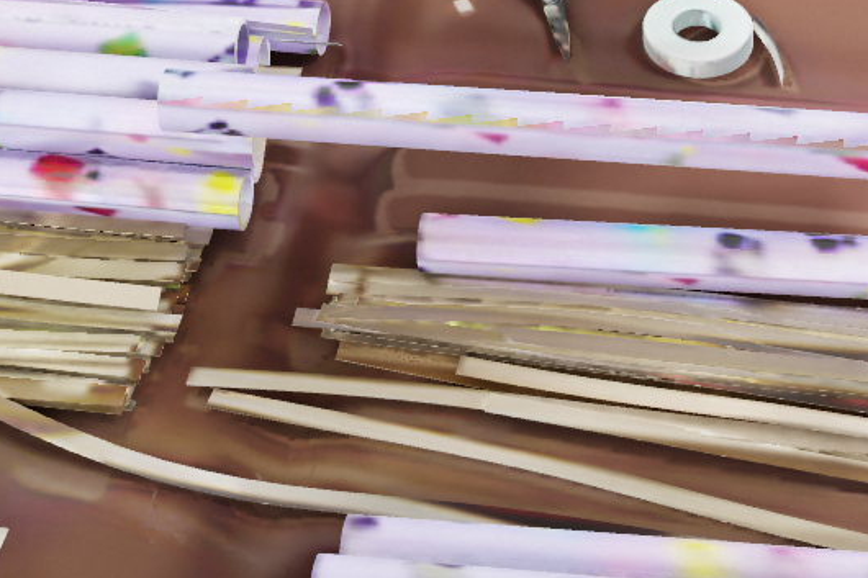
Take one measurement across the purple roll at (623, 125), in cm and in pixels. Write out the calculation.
Actual span ≈ 2.7 cm
Edge pixels: (621, 161), (625, 98)
Span in pixels = √((625 − 621)² + (161 − 98)²) = 63 px
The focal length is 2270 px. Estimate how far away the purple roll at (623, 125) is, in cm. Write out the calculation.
Distance from the camera = focal length × actual span / span in pixels = 2270 × 2.7 / 63 = 97.3 cm
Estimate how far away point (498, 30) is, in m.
1.166
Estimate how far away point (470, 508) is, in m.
0.922
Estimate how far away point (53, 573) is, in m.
0.909
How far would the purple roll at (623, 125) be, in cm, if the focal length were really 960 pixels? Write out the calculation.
Distance from the camera = focal length × actual span / span in pixels = 960 × 2.7 / 63 = 41.1 cm
